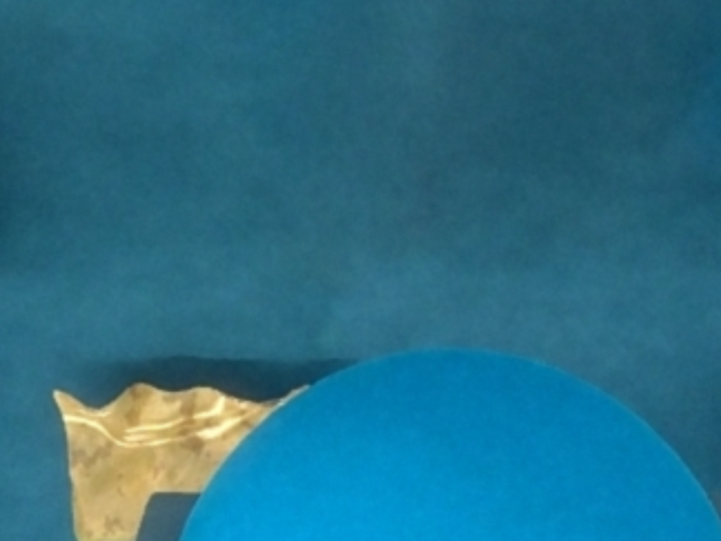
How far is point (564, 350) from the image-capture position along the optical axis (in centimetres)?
22.7

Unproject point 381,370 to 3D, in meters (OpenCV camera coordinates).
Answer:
(0.002, 0.010, 0.097)

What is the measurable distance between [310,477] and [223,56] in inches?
4.77

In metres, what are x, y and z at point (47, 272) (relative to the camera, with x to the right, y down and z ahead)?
(-0.069, 0.000, 0.220)

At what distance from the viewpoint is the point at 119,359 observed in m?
0.23

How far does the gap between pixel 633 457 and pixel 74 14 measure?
0.14 m

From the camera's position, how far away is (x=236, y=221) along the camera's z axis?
210mm

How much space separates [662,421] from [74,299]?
14.5 cm

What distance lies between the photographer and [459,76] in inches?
7.46

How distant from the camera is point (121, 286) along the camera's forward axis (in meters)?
0.22

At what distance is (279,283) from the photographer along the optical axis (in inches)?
8.63

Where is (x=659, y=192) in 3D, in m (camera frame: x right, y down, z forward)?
(0.064, -0.017, 0.202)

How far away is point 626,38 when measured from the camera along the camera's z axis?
18.4cm

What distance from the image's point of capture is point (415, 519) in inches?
3.13

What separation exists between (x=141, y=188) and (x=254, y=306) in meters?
0.04

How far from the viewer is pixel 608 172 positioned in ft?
0.66
